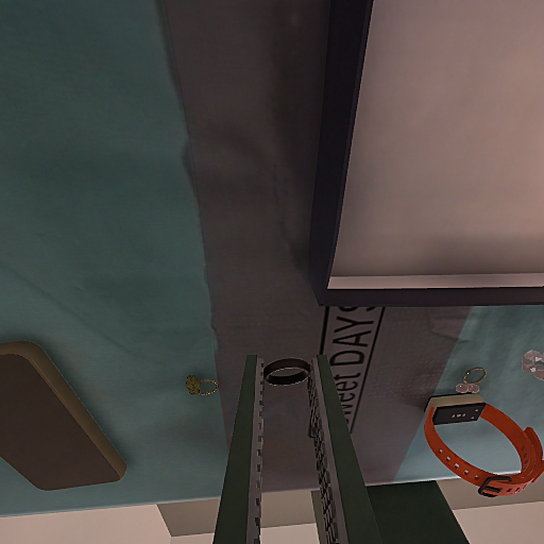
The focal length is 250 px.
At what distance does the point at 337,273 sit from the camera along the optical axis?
0.148 meters

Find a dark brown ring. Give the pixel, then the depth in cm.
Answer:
(306, 371), 11.5 cm

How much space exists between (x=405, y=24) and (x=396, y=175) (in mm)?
56

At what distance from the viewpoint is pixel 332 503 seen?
7.8 cm

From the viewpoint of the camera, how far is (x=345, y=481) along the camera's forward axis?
7.8cm

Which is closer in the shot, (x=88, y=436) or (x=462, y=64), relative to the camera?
(x=462, y=64)

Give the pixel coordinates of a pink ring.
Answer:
(469, 386)

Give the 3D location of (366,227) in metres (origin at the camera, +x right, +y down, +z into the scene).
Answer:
(0.050, -0.023, 0.136)

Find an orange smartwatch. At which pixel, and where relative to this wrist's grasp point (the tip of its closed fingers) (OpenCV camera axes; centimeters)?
[532,445], offset (17.9, 7.5, 6.1)

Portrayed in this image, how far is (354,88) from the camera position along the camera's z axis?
8.2 cm

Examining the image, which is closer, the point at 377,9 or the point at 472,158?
the point at 377,9

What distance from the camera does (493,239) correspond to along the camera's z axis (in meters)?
0.145

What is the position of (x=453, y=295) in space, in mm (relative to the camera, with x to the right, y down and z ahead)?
(95, 13, 133)

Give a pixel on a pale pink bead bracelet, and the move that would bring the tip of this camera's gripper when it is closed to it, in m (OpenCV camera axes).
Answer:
(530, 357), offset (0.187, 0.015, 0.070)

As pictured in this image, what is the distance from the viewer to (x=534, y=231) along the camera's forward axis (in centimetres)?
14.4

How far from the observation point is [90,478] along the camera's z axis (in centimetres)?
21.6

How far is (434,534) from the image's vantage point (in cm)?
27.6

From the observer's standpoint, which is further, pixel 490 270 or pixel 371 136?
pixel 490 270

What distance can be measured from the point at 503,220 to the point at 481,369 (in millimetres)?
125

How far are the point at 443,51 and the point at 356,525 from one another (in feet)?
0.551
